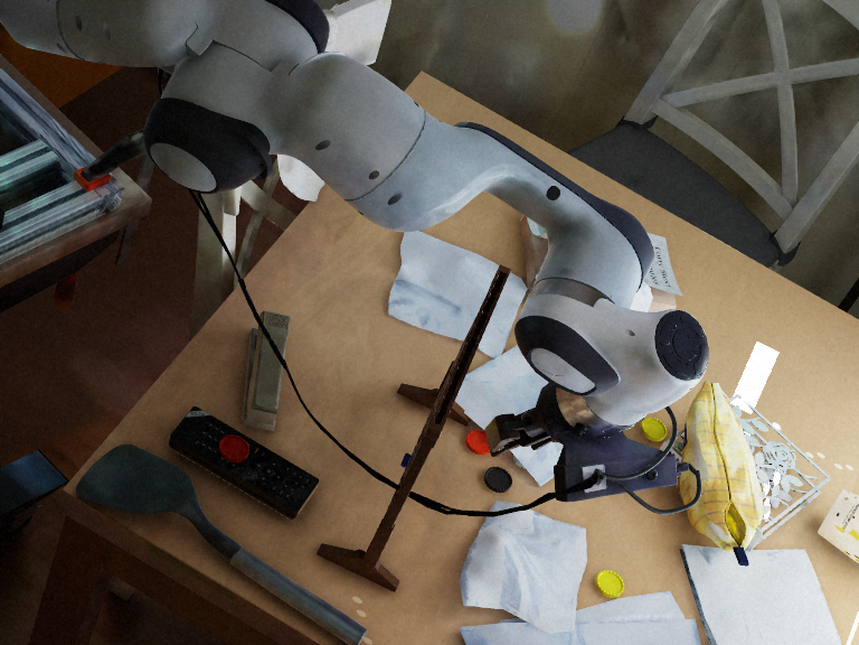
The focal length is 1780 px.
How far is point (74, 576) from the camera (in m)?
1.928
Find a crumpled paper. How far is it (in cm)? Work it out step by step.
Position in the image: (507, 543)
Edge pixels: (470, 548), (579, 584)
Apparent size = √((579 − 470)² + (584 − 548)²) = 115 px
Physical size ≈ 13.2 cm
Depth = focal length × physical size / apparent size = 1780 × 13.2 / 115 = 204.3 cm
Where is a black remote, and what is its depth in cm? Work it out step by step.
Position in the image: (192, 439)
Edge pixels: (178, 424), (307, 501)
Apparent size = √((307 − 178)² + (501 − 424)²) = 150 px
Physical size ≈ 16.1 cm
Depth = focal length × physical size / apparent size = 1780 × 16.1 / 150 = 191.1 cm
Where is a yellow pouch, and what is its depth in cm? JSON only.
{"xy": [726, 454], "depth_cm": 205.1}
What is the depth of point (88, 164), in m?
2.121
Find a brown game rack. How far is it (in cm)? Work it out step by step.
Position in the image: (428, 440)
Edge pixels: (355, 573), (503, 266)
Apparent size = √((503 − 355)² + (573 − 266)²) = 341 px
Physical size ≈ 35.9 cm
Depth = focal length × physical size / apparent size = 1780 × 35.9 / 341 = 187.4 cm
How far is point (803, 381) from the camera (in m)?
2.306
